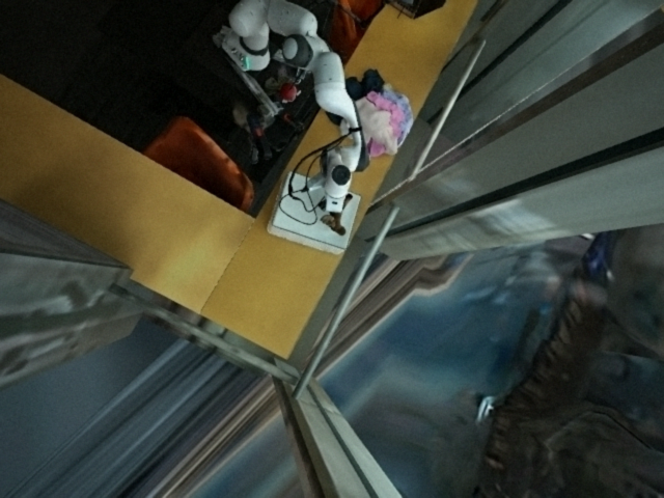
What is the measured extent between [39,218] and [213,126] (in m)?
1.147

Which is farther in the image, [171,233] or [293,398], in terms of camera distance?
[171,233]

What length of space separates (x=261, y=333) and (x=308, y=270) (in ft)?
1.207

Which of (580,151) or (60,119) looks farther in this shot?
(60,119)

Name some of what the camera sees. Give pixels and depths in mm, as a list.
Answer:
- purple patterned clothing (387, 90): 2012 mm
- pink clothing (394, 116): 1993 mm

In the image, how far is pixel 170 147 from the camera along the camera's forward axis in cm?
199.4

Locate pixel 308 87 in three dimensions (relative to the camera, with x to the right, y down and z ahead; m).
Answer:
(-0.116, -0.803, 1.971)

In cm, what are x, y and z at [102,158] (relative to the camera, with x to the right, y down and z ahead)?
(-102.5, -40.5, 176.7)

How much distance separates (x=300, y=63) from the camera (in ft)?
4.527

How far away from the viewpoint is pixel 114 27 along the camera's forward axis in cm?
182.2

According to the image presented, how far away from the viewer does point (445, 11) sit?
2.206 metres

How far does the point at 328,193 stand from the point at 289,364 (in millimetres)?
1463

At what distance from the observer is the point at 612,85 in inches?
29.24

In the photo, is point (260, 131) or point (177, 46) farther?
point (177, 46)

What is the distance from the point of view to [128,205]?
5.814ft

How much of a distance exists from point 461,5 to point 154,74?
1.928 m

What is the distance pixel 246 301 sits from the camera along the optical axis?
1.844 meters

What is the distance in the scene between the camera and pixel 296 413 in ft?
4.757
